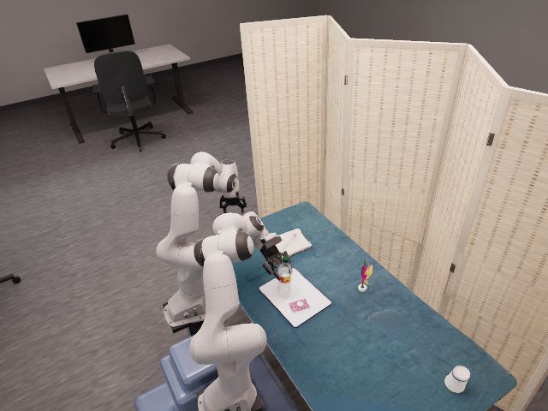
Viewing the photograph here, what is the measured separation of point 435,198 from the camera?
7.465ft

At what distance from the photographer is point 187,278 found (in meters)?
1.755

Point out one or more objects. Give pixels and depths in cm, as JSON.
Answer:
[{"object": "white cup", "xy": [459, 381], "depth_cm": 154.0}, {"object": "clear plastic bottle", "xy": [287, 273], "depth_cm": 186.8}, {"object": "white board", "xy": [295, 318], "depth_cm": 188.0}]

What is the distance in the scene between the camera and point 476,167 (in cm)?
167.4

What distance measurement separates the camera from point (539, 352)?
1.857 m

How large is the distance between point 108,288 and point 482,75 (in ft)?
9.060

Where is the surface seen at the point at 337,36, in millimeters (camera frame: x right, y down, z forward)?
(336, -890, 2181)

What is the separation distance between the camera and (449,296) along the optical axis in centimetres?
204.9

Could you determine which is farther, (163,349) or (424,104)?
(163,349)

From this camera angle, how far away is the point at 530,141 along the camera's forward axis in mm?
1452

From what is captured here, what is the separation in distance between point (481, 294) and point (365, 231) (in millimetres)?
838

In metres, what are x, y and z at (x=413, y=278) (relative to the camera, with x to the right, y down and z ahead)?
(0.913, 0.481, 2.719)

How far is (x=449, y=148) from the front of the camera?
203.5cm

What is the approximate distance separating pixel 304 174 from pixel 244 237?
1.591m

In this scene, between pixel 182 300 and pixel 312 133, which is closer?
pixel 182 300

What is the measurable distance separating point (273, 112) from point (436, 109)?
3.347 ft

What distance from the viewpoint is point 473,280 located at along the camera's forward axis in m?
1.907
